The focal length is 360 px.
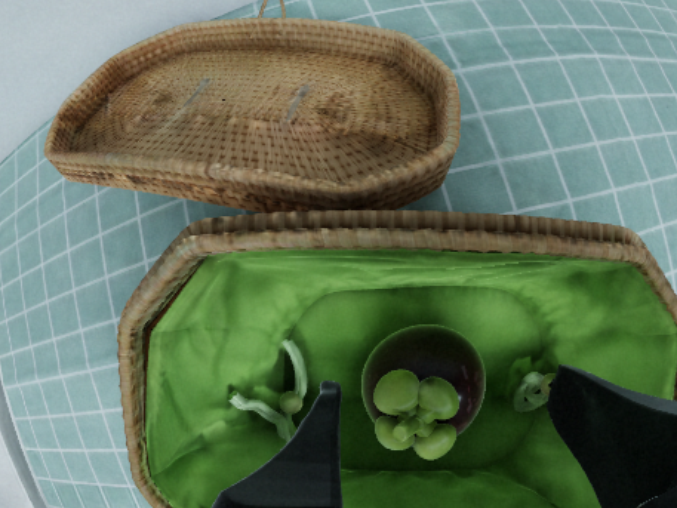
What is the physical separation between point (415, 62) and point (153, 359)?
234mm

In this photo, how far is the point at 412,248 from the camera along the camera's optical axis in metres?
0.118

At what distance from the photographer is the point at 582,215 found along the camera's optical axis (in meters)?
0.225

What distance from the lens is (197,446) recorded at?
0.164 meters

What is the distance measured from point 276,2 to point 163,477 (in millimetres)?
363

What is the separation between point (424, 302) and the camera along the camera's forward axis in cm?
20.5

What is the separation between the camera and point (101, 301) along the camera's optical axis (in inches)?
10.47

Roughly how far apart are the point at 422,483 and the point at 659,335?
152 millimetres

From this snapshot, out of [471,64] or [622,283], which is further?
[471,64]

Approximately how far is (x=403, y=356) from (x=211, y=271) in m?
0.092

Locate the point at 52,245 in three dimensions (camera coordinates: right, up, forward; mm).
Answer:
(-283, 16, 280)

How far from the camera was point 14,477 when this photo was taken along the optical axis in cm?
26.8

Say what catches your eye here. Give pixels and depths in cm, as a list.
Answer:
- dark purple mangosteen fruit (411, 384): 14.1 cm
- brown wicker basket lid (175, 113): 21.4 cm

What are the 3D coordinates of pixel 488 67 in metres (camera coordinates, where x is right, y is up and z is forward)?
(0.118, 0.150, 0.245)

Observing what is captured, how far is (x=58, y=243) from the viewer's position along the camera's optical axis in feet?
0.915

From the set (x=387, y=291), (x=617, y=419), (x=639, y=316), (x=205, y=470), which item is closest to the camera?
(x=617, y=419)

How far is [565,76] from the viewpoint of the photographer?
0.236 meters
